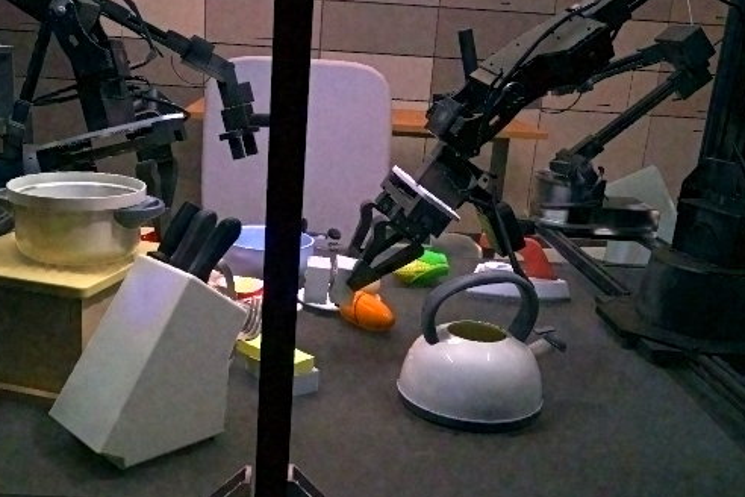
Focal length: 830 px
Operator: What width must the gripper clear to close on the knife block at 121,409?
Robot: Something like 0.115 metres.
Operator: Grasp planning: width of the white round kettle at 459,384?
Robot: My estimate is 0.107 metres.
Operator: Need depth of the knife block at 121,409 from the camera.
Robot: About 0.572 metres from the camera.
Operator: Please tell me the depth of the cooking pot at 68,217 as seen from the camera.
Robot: Close to 0.664 metres.
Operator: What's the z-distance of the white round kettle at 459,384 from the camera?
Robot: Estimated at 0.676 metres.
